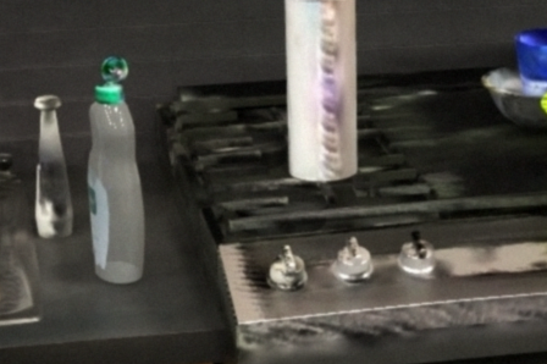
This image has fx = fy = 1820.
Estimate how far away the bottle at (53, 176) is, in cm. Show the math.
Actual size: about 17.2 cm
Opposite edges: (53, 96), (54, 238)
Size in the image = sqrt((54 - 53)^2 + (238 - 96)^2) = 142 px
Depth = focal length * actual size / size in the image = 1820 * 17.2 / 142 = 220.5 cm
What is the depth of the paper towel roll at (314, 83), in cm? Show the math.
Actual size: about 7.8 cm
Opposite edges: (286, 84), (356, 83)
Size in the image = sqrt((356 - 286)^2 + (84 - 83)^2) = 70 px
Depth = focal length * actual size / size in the image = 1820 * 7.8 / 70 = 202.8 cm
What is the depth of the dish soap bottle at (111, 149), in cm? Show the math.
Actual size: about 24.6 cm
Opposite edges: (104, 62), (123, 283)
Size in the image = sqrt((123 - 104)^2 + (283 - 62)^2) = 222 px
Depth = focal length * actual size / size in the image = 1820 * 24.6 / 222 = 201.7 cm
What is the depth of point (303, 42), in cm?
200.7
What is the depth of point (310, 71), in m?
2.015
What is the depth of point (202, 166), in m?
2.156
